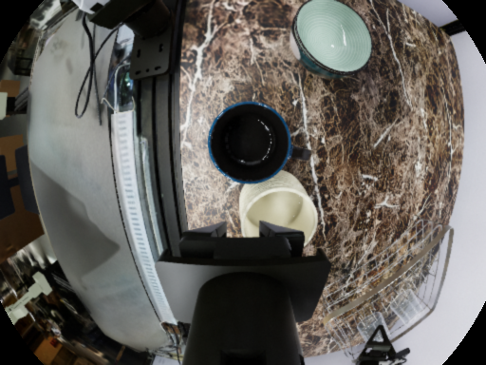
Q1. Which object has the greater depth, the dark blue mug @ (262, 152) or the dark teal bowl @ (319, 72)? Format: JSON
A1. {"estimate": "dark blue mug"}

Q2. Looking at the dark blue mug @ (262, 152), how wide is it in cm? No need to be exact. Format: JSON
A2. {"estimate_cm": 9}

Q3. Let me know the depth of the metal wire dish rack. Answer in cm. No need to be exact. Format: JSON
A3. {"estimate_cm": 23}

